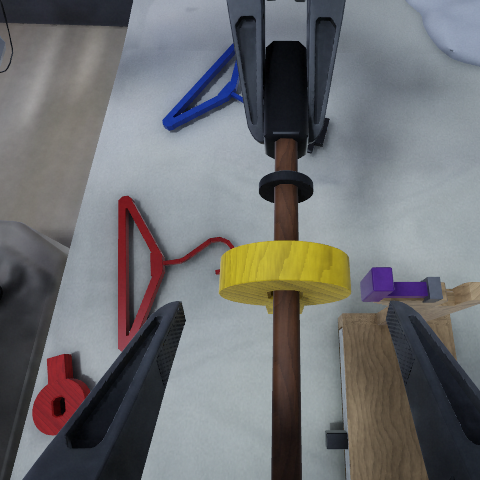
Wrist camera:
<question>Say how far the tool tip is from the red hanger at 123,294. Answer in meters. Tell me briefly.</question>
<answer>The fingertips are 0.335 meters from the red hanger at 123,294.</answer>
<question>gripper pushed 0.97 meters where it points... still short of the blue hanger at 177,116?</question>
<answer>No</answer>
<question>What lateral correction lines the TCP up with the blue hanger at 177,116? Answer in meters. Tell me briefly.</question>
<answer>Something like 0.149 meters to the left.</answer>
